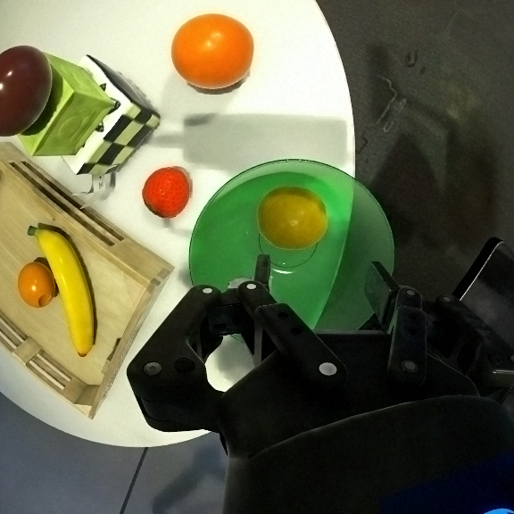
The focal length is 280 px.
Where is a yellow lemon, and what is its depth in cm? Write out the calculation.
Position in the image: (298, 224)
Opposite edges: (257, 217), (327, 217)
Size in pixels = 327 - 257 = 70 px
Physical size: about 5.8 cm
Depth = focal length * physical size / size in pixels = 280 * 5.8 / 70 = 23.2 cm
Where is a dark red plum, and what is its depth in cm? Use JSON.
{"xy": [20, 93], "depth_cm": 8.7}
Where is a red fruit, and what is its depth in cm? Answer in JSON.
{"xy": [170, 191], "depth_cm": 22.8}
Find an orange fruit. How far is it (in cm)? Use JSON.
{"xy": [31, 285], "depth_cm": 25.0}
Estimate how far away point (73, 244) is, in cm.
28.0
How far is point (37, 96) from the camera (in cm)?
9.8
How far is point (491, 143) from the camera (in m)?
0.878
